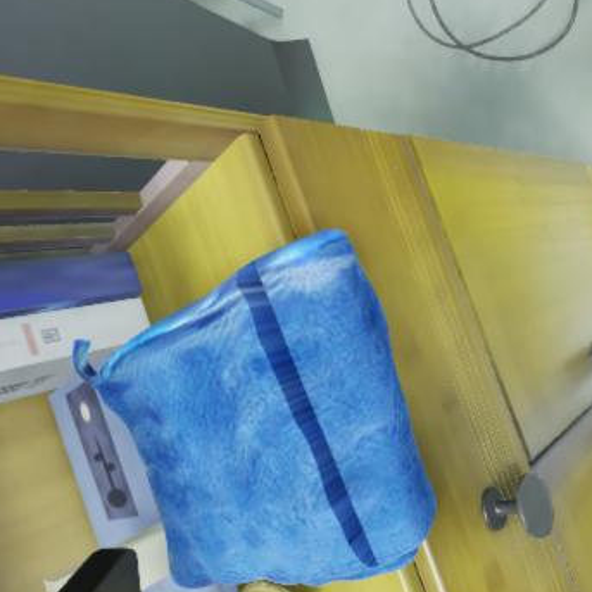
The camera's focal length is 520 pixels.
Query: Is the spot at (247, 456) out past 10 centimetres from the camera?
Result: yes
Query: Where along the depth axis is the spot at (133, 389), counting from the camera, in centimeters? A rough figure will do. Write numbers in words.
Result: thirty-three centimetres
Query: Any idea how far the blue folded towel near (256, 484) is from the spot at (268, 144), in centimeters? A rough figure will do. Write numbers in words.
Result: twenty centimetres
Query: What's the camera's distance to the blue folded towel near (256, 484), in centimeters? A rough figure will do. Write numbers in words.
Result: twenty-seven centimetres
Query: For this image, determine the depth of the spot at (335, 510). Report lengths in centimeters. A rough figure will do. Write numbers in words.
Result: twenty-five centimetres
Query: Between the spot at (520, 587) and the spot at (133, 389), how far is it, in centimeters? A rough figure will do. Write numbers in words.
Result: twenty-eight centimetres
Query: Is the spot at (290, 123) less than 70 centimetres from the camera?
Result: yes
